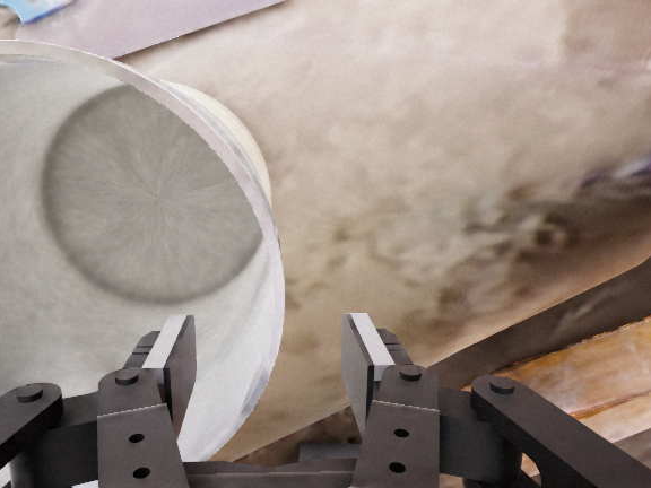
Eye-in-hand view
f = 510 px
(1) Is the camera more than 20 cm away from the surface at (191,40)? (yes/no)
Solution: Yes.
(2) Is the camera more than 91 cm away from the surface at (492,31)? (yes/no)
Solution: No.
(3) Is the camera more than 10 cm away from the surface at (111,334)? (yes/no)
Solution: Yes.
